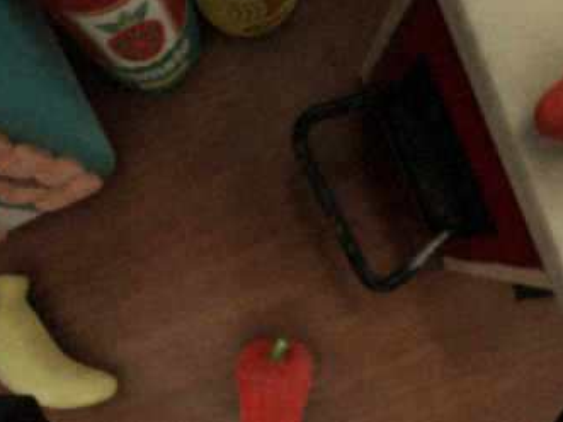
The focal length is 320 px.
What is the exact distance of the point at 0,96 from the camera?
10.7 centimetres

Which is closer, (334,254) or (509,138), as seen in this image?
(509,138)

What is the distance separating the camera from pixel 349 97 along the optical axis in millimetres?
165

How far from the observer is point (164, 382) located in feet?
0.62

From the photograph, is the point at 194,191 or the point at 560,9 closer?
the point at 560,9

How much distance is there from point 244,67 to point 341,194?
0.317 ft

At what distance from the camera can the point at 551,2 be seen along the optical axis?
11.0 cm

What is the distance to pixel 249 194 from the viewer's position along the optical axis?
20.5cm

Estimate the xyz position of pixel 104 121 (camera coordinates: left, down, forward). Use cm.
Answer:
(10.9, -4.7, 20.9)

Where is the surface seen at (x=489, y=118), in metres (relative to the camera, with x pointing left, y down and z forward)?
(-0.068, -0.026, 0.113)

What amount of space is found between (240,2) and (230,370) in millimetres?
209

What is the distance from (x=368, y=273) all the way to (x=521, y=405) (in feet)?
0.53

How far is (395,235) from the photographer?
0.20 meters

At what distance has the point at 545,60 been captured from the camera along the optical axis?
0.11 metres

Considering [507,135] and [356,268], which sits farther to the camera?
[356,268]

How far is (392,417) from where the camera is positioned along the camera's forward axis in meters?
0.19
